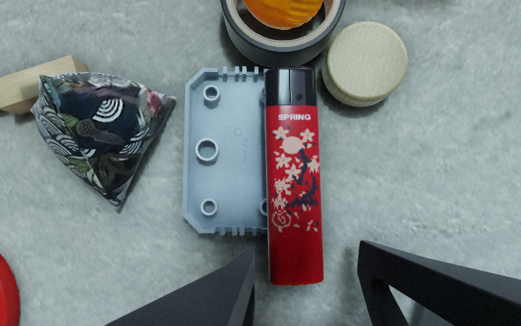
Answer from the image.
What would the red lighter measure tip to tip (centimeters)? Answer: 8.0
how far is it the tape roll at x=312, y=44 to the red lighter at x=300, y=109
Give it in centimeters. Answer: 2.6
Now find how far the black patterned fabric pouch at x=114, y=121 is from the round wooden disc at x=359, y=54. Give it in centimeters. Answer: 9.5
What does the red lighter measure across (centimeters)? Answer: 2.0
